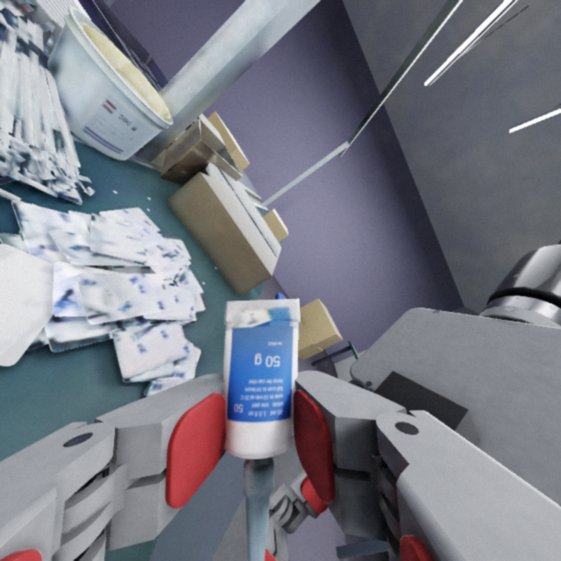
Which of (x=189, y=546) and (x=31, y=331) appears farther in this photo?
(x=189, y=546)

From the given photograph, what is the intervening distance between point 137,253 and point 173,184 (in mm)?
326

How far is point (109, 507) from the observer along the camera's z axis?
5.4 cm

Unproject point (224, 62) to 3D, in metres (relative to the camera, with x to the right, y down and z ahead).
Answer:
(-0.093, -0.363, 0.302)

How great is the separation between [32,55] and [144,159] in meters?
0.168

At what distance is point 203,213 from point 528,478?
1.472 ft

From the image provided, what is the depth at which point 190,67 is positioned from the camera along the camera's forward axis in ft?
1.006

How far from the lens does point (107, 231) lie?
19.3cm

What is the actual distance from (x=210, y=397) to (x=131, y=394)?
13.4cm

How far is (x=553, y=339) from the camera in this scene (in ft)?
0.382

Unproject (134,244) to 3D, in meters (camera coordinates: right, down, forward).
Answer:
(-0.166, -0.041, 0.207)

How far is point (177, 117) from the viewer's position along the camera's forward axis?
335 mm

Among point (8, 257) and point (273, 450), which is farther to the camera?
point (8, 257)

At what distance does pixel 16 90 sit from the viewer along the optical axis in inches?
7.06

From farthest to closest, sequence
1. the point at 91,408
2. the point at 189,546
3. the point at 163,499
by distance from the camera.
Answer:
1. the point at 189,546
2. the point at 91,408
3. the point at 163,499

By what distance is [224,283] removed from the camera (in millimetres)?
399

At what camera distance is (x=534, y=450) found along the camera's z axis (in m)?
0.084
